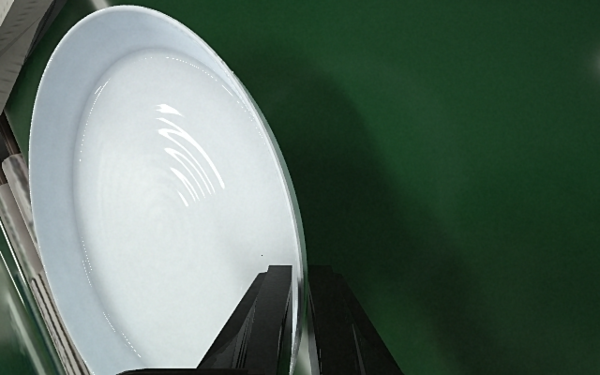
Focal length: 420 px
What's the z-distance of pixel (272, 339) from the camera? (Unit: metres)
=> 0.091 m
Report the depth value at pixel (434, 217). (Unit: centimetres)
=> 18.4 cm
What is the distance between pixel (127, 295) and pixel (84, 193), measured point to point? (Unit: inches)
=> 2.3 in
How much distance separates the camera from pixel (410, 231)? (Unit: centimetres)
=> 19.1 cm
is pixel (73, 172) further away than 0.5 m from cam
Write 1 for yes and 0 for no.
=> 0
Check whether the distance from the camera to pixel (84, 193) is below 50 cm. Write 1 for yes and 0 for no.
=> 1
